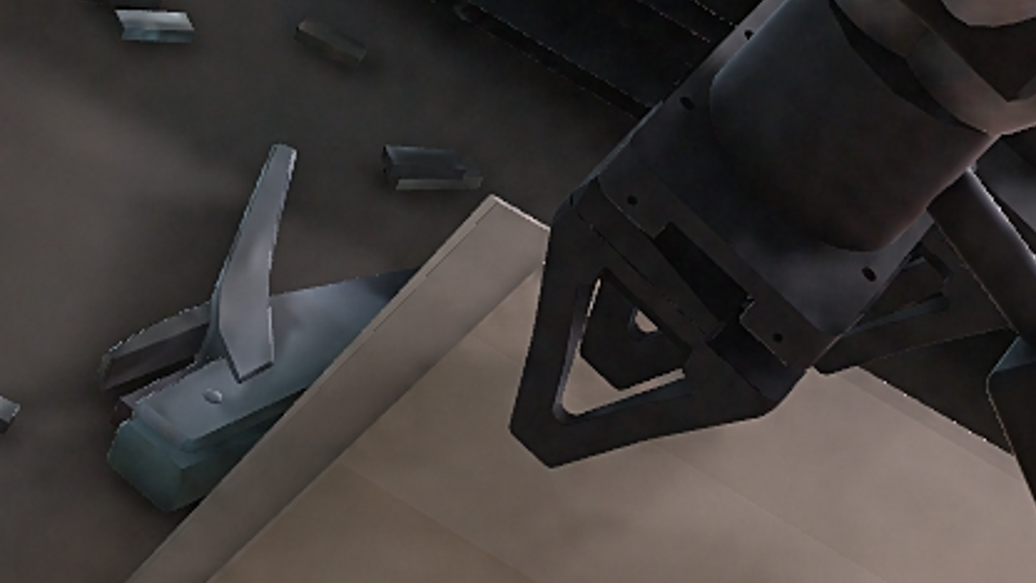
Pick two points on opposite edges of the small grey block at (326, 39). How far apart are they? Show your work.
Physical size: about 2.3 cm
Opposite edges: (299, 26), (363, 58)
Size in the image = sqrt((363 - 299)^2 + (58 - 26)^2) = 72 px
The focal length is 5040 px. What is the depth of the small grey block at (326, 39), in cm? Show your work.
Depth = focal length * physical size / size in the image = 5040 * 2.3 / 72 = 161.0 cm
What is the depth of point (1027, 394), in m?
1.15
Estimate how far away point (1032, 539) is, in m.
1.45
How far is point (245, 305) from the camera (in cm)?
143.2
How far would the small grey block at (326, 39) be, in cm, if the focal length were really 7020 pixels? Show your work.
Depth = focal length * physical size / size in the image = 7020 * 2.3 / 72 = 224.2 cm
